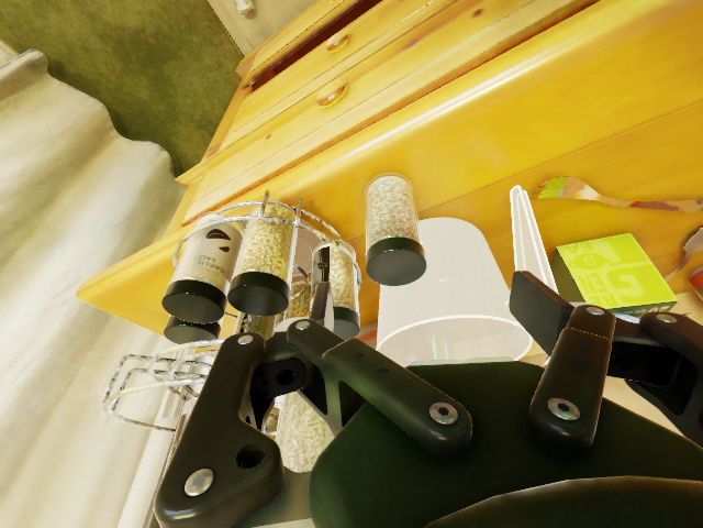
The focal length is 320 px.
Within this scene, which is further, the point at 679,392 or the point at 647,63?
the point at 647,63

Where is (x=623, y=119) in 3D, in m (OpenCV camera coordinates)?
(0.200, -0.106, 0.239)

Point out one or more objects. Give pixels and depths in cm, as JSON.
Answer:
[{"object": "spice jar", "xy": [265, 238], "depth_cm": 24.8}, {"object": "wire spice rack", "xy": [177, 382], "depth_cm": 17.2}]

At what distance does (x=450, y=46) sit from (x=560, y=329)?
323mm

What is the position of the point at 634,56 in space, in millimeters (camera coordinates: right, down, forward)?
(180, -132, 207)

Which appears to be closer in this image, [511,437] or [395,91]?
[511,437]

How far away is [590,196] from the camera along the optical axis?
28.6 centimetres

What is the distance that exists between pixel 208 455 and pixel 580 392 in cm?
8.2

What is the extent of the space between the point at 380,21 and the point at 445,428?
24.02 inches

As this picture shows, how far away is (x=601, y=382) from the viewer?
7.6 centimetres

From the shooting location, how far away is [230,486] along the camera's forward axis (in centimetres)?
6.2

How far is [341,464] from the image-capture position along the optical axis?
2.64 inches

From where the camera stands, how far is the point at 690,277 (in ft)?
1.254

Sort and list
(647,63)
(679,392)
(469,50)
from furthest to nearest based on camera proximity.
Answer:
(469,50) → (647,63) → (679,392)

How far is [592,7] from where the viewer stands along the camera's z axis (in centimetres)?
20.9

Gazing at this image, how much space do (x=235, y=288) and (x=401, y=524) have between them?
19.2cm

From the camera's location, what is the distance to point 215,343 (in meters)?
0.200

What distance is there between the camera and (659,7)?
0.189 metres
